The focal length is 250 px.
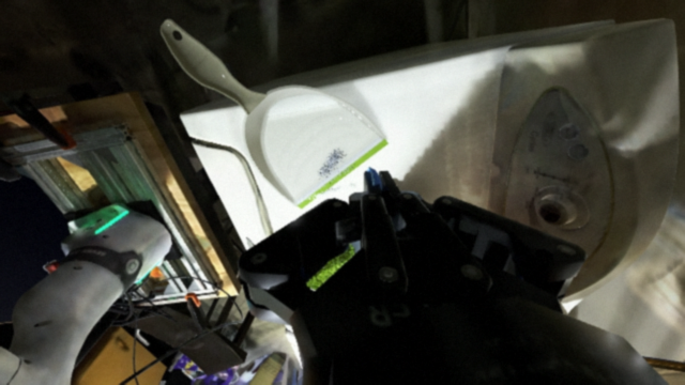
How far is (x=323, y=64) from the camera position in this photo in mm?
1163

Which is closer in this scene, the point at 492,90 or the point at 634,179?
the point at 634,179

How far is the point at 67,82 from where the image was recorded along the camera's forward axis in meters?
1.194

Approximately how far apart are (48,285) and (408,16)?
1360 millimetres

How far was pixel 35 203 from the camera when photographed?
617 millimetres

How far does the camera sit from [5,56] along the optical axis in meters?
1.140

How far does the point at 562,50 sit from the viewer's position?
11.82 inches

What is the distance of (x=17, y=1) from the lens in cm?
104.4

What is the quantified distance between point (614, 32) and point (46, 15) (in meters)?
1.843

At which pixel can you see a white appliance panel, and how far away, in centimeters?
[219, 159], 48.1 centimeters

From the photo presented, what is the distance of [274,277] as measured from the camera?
3.31 inches

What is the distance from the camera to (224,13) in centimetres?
106.7

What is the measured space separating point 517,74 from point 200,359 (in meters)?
1.510

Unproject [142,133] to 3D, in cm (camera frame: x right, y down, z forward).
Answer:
(-42.7, -12.7, 53.7)

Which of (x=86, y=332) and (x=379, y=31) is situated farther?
(x=379, y=31)

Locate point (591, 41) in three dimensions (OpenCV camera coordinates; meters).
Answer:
(0.277, -0.169, 0.279)

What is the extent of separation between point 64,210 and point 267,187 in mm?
524

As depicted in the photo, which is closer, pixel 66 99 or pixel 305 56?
pixel 305 56
